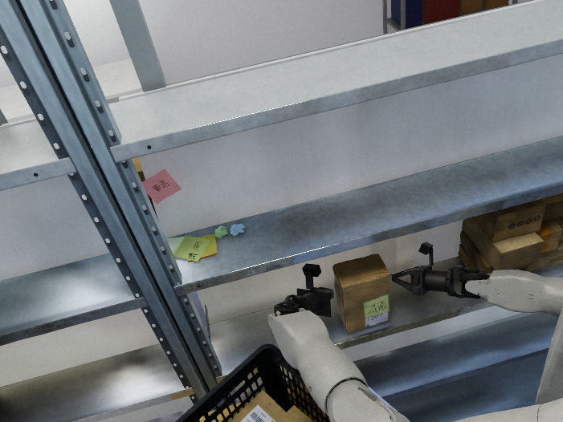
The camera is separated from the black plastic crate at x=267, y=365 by 51.1 inches.
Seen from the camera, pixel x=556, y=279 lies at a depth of 44.9 inches.
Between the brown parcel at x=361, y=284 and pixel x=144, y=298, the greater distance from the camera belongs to the brown parcel at x=361, y=284.
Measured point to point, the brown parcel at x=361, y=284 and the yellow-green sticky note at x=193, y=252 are 18.1 inches apart.
